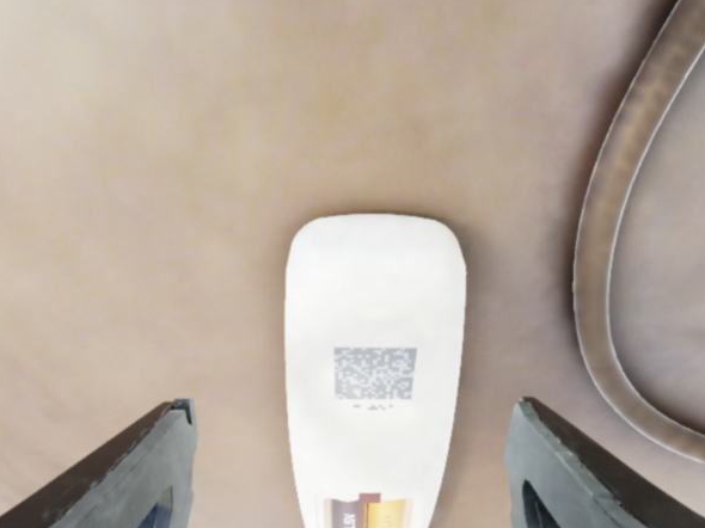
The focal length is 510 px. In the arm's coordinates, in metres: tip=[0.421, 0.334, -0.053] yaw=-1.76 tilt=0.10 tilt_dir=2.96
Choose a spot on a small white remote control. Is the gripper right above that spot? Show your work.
Small white remote control: at (406, 333)
Going straight down, the gripper lands at: (353, 364)
Offset right in the image ≈ 0.010 m
Offset up in the image ≈ 0.010 m
Image right, in the arm's axes = (cos(yaw), sin(yaw)) = (cos(-1.76), sin(-1.76)) = (-0.188, -0.982)
Image up, in the arm's axes = (-sin(yaw), cos(yaw)) = (0.982, -0.188)
Move = offset right * image right + offset up * image up = 0.010 * (-0.188, -0.982) + 0.010 * (0.982, -0.188) = (0.008, -0.012) m
New position = tip + move = (0.421, 0.334) + (0.008, -0.012) = (0.429, 0.322) m
Length of the move = sqrt(0.008^2 + (-0.012)^2) = 0.014 m
Lined up (within 0.02 m)? 0.014 < 0.02, so yes
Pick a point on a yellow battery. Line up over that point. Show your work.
Yellow battery: at (379, 526)
Going straight down, the gripper lands at: (353, 364)
Offset right in the image ≈ 0.007 m
Offset up in the image ≈ -0.064 m
Image right, in the arm's axes = (cos(yaw), sin(yaw)) = (cos(-1.76), sin(-1.76)) = (-0.188, -0.982)
Image up, in the arm's axes = (-sin(yaw), cos(yaw)) = (0.982, -0.188)
Move = offset right * image right + offset up * image up = 0.007 * (-0.188, -0.982) + (-0.064) * (0.982, -0.188) = (-0.064, 0.005) m
New position = tip + move = (0.421, 0.334) + (-0.064, 0.005) = (0.357, 0.339) m
Length of the move = sqrt((-0.064)^2 + 0.005^2) = 0.064 m
Lined up already (within 0.02 m)? 0.064 >= 0.02, so no
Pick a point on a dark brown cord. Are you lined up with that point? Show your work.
Dark brown cord: at (611, 177)
Going straight down, the gripper lands at: (353, 364)
Offset right in the image ≈ 0.048 m
Offset up in the image ≈ 0.038 m
Image right, in the arm's axes = (cos(yaw), sin(yaw)) = (cos(-1.76), sin(-1.76)) = (-0.188, -0.982)
Image up, in the arm's axes = (-sin(yaw), cos(yaw)) = (0.982, -0.188)
Move = offset right * image right + offset up * image up = 0.048 * (-0.188, -0.982) + 0.038 * (0.982, -0.188) = (0.028, -0.054) m
New position = tip + move = (0.421, 0.334) + (0.028, -0.054) = (0.449, 0.280) m
Length of the move = sqrt(0.028^2 + (-0.054)^2) = 0.061 m
Lined up (within 0.02 m)? 0.061 >= 0.02, so no
